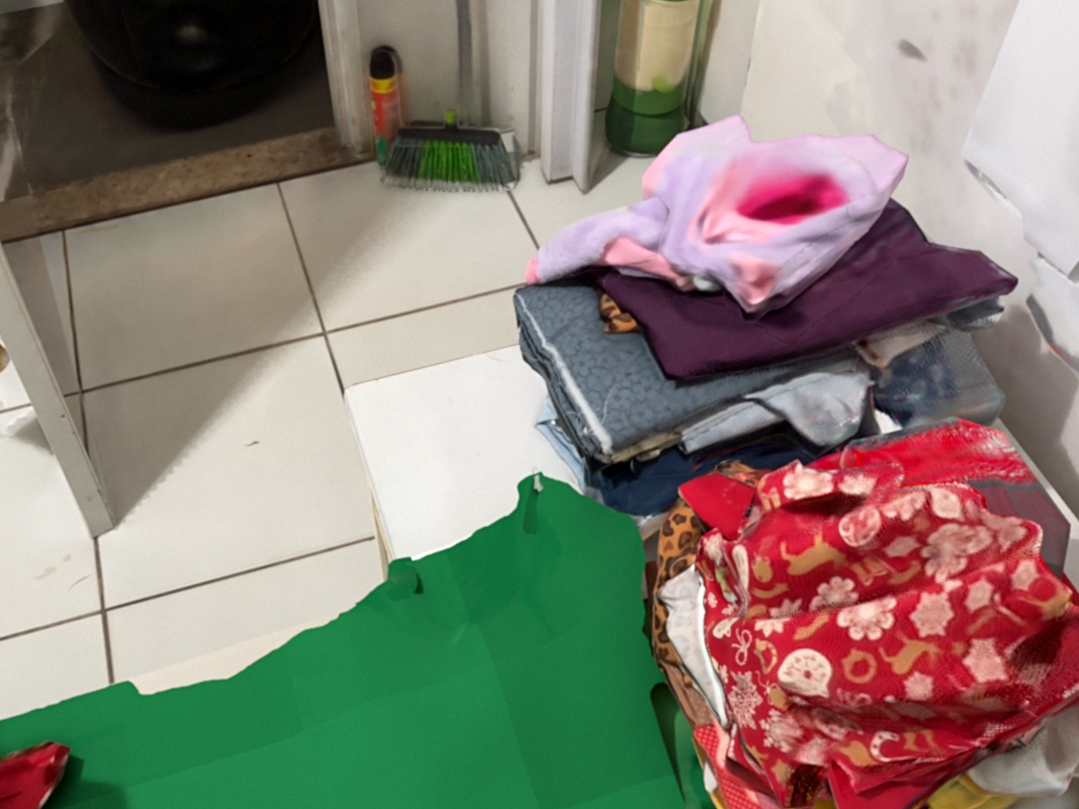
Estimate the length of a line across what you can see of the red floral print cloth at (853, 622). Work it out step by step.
Physical size ≈ 26.2 cm
Endpoints: (712, 672), (1067, 548)
Apparent size = √((1067 - 712)² + (672 - 548)²) = 376 px
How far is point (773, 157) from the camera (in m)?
0.921
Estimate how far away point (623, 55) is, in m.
2.416
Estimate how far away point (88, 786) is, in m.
0.851
